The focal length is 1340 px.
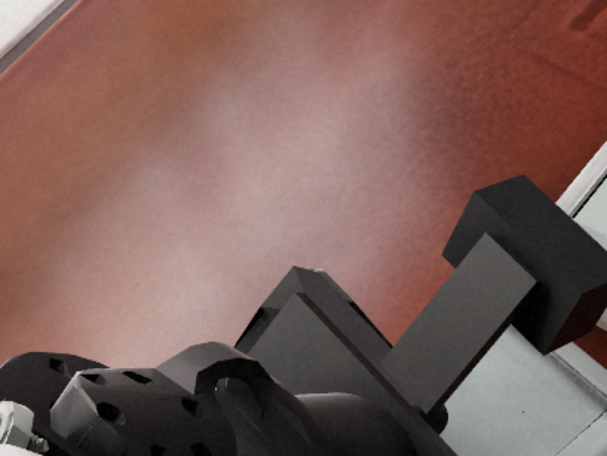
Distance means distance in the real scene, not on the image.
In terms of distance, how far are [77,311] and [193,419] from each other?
1.067 feet

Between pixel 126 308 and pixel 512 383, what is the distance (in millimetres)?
189

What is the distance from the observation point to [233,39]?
69.4cm

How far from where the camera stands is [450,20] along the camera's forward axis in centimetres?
67.8

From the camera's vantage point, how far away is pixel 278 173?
2.077 feet

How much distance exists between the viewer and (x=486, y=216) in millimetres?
360

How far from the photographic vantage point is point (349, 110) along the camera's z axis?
2.134ft

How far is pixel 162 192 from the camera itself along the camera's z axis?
637 mm

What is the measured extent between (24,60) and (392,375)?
400mm

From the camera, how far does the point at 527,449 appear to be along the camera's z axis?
1.559 feet

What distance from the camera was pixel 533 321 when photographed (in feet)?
1.169

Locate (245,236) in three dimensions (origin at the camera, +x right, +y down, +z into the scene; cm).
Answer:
(-2.6, 0.4, 61.2)

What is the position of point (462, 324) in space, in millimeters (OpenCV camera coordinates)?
(43, 26, 357)

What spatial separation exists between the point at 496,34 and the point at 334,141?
0.334 ft

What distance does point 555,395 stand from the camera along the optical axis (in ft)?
1.594

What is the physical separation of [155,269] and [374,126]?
0.410 feet

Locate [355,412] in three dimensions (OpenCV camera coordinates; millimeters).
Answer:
(14, 51, 369)
